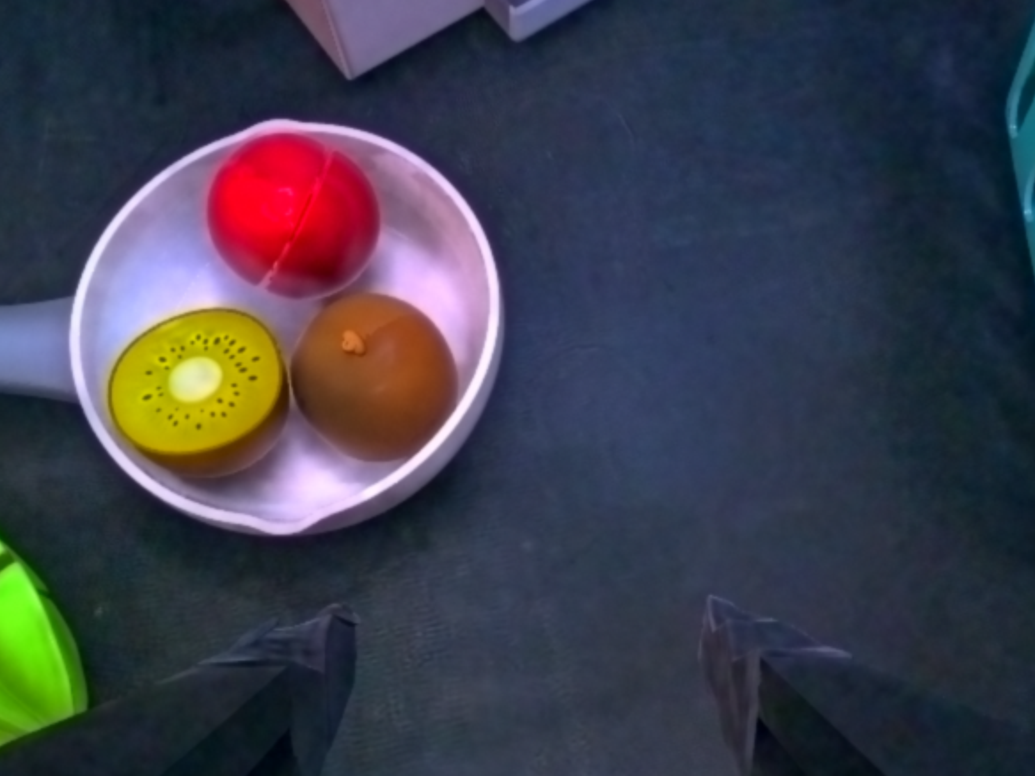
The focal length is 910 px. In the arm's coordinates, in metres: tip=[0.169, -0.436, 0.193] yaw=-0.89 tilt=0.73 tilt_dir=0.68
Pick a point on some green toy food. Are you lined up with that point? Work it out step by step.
Green toy food: at (18, 640)
Where the gripper would land if lowered straight down: (535, 656)
Gap right in the picture ~ -0.125 m
Gap up in the picture ~ 0.002 m
Picture right, in the arm's axes = (cos(yaw), sin(yaw)) = (cos(-0.89), sin(-0.89)) = (0.629, -0.777)
Picture up, in the arm's axes = (-sin(yaw), cos(yaw)) = (0.777, 0.629)
Move = gap right * picture right + gap up * picture up = -0.125 * (0.629, -0.777) + 0.002 * (0.777, 0.629) = (-0.077, 0.098) m
New position = tip + move = (0.169, -0.436) + (-0.077, 0.098) = (0.092, -0.338) m
Distance to move = sqrt((-0.077)**2 + 0.098**2) = 0.125 m
Lined up (within 0.02 m)? 0.125 >= 0.02, so no
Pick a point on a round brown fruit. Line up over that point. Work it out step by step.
Round brown fruit: at (352, 384)
Where the gripper would land if lowered straight down: (535, 656)
Gap right in the picture ~ -0.048 m
Gap up in the picture ~ 0.067 m
Picture right, in the arm's axes = (cos(yaw), sin(yaw)) = (cos(-0.89), sin(-0.89)) = (0.629, -0.777)
Picture up, in the arm's axes = (-sin(yaw), cos(yaw)) = (0.777, 0.629)
Move = gap right * picture right + gap up * picture up = -0.048 * (0.629, -0.777) + 0.067 * (0.777, 0.629) = (0.022, 0.079) m
New position = tip + move = (0.169, -0.436) + (0.022, 0.079) = (0.191, -0.357) m
Distance to move = sqrt(0.022**2 + 0.079**2) = 0.082 m
Lined up already (within 0.02 m)? 0.082 >= 0.02, so no
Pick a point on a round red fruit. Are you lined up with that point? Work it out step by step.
Round red fruit: at (309, 260)
Where the gripper would land if lowered straight down: (535, 656)
Gap right in the picture ~ -0.060 m
Gap up in the picture ~ 0.100 m
Picture right, in the arm's axes = (cos(yaw), sin(yaw)) = (cos(-0.89), sin(-0.89)) = (0.629, -0.777)
Picture up, in the arm's axes = (-sin(yaw), cos(yaw)) = (0.777, 0.629)
Move = gap right * picture right + gap up * picture up = -0.060 * (0.629, -0.777) + 0.100 * (0.777, 0.629) = (0.040, 0.110) m
New position = tip + move = (0.169, -0.436) + (0.040, 0.110) = (0.209, -0.326) m
Distance to move = sqrt(0.040**2 + 0.110**2) = 0.117 m
Lined up (within 0.02 m)? 0.117 >= 0.02, so no
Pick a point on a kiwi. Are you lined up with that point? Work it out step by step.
Kiwi: at (185, 403)
Where the gripper would land if lowered straight down: (535, 656)
Gap right in the picture ~ -0.091 m
Gap up in the picture ~ 0.062 m
Picture right, in the arm's axes = (cos(yaw), sin(yaw)) = (cos(-0.89), sin(-0.89)) = (0.629, -0.777)
Picture up, in the arm's axes = (-sin(yaw), cos(yaw)) = (0.777, 0.629)
Move = gap right * picture right + gap up * picture up = -0.091 * (0.629, -0.777) + 0.062 * (0.777, 0.629) = (-0.009, 0.110) m
New position = tip + move = (0.169, -0.436) + (-0.009, 0.110) = (0.160, -0.326) m
Distance to move = sqrt((-0.009)**2 + 0.110**2) = 0.110 m
Lined up (within 0.02 m)? 0.110 >= 0.02, so no
